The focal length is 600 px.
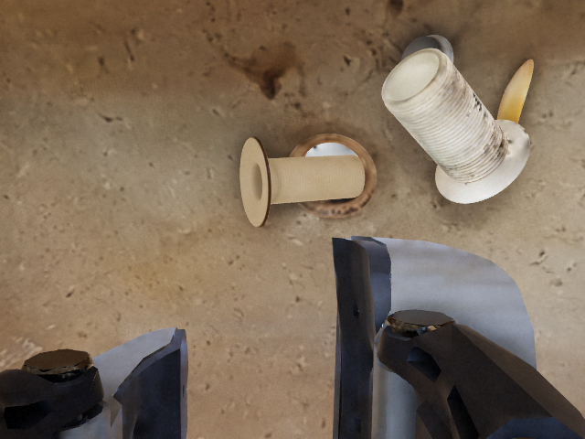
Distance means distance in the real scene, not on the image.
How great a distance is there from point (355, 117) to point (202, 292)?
0.17m

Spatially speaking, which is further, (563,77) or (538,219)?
(538,219)

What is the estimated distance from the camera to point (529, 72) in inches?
13.11

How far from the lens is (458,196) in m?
0.34

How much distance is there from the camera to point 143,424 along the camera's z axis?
9.2cm

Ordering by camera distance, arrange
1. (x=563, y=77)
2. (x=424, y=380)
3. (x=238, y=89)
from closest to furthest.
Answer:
(x=424, y=380), (x=563, y=77), (x=238, y=89)

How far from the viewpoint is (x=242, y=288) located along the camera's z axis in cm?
44.1

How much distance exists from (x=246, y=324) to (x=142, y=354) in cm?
35.2

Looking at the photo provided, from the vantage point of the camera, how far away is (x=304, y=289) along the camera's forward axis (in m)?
0.43

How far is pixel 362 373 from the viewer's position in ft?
0.30

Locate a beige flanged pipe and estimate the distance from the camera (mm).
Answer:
[306,172], 372 mm

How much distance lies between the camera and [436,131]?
303mm

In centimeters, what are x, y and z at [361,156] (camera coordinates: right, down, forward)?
(4.5, -4.0, 38.7)

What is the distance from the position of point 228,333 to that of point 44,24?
241 millimetres

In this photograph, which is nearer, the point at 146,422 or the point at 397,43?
the point at 146,422

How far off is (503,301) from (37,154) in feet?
1.25

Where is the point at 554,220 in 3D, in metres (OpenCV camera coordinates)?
(0.164, 0.001, 0.376)

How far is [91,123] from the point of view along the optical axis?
0.40 m

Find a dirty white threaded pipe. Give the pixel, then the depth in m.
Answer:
(432,106), 0.292 m
